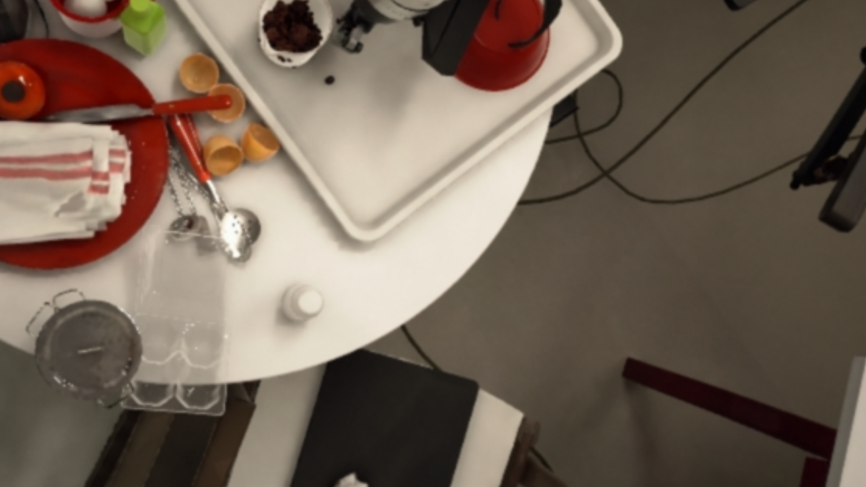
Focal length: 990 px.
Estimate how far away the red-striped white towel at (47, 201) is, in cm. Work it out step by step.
True size ≈ 10.6 cm
Edge pixels: (43, 141), (51, 240)
Apparent size = √((51 - 43)² + (240 - 141)²) = 99 px
Distance = focal length × true size / apparent size = 990 × 10.6 / 99 = 106.0 cm
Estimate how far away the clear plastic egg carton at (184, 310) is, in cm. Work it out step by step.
True size ≈ 20.0 cm
Edge pixels: (172, 410), (194, 229)
Apparent size = √((194 - 172)² + (410 - 229)²) = 182 px
Distance = focal length × true size / apparent size = 990 × 20.0 / 182 = 108.8 cm
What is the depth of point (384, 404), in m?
1.517
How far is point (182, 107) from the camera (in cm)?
112.3
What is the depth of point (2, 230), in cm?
104.4
